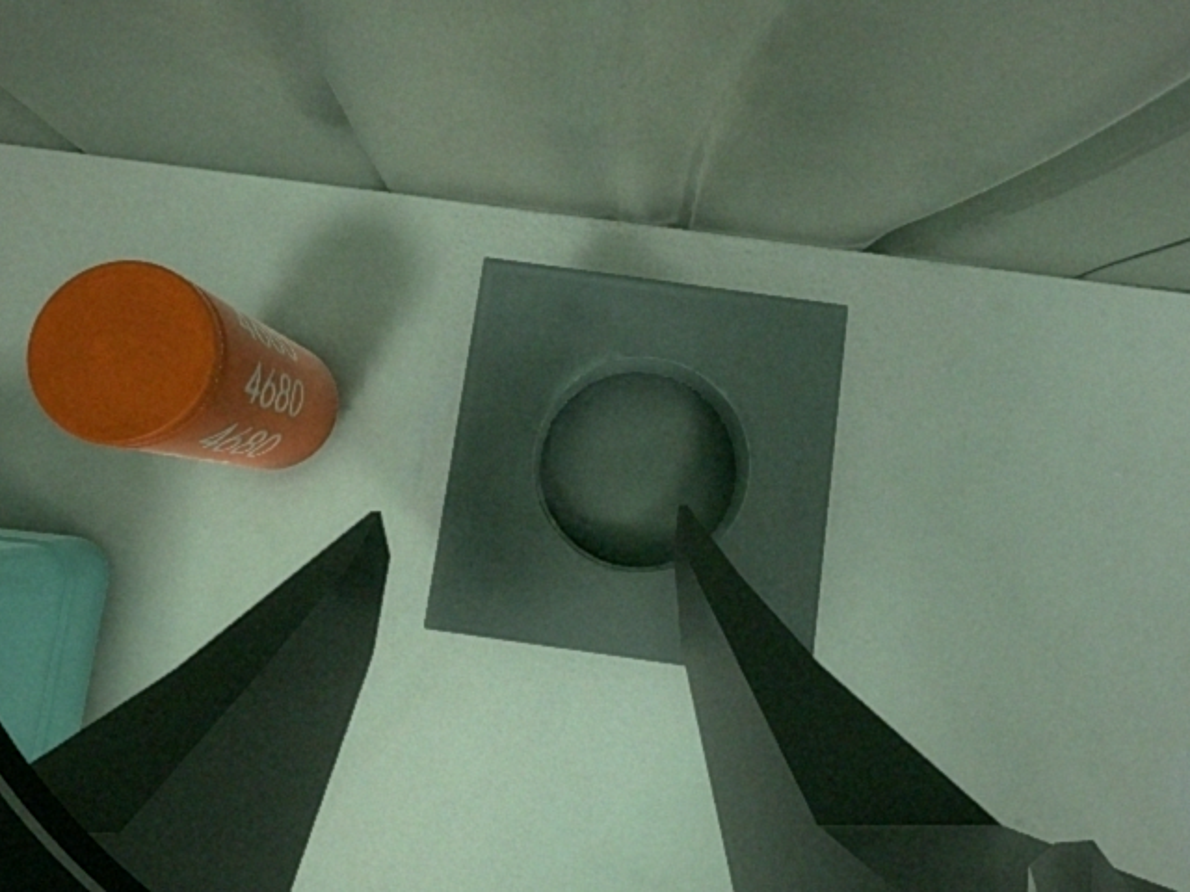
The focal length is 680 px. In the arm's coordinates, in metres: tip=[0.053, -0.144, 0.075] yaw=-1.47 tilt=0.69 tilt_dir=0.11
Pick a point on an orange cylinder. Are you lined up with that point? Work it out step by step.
Orange cylinder: pixel (179, 365)
Spot straight below the gripper: (548, 538)
Gap right in the image ≈ -0.089 m
Gap up in the image ≈ 0.041 m
Image right, in the arm's axes = (cos(yaw), sin(yaw)) = (cos(-1.47), sin(-1.47)) = (0.101, -0.995)
Image up, in the arm's axes = (-sin(yaw), cos(yaw)) = (0.995, 0.101)
Move = gap right * image right + gap up * image up = -0.089 * (0.101, -0.995) + 0.041 * (0.995, 0.101) = (0.032, 0.093) m
New position = tip + move = (0.053, -0.144) + (0.032, 0.093) = (0.085, -0.051) m
Distance to move = sqrt(0.032^2 + 0.093^2) = 0.098 m
Lined up (within 0.02 m)? 0.098 >= 0.02, so no
